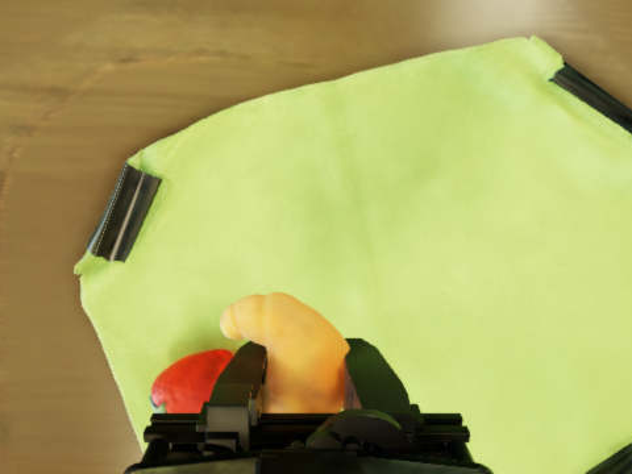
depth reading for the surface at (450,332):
26.7 cm
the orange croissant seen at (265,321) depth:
17.6 cm
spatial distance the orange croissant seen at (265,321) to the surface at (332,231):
8.7 cm
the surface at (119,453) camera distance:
28.3 cm
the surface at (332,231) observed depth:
25.3 cm
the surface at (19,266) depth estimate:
25.6 cm
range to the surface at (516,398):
27.7 cm
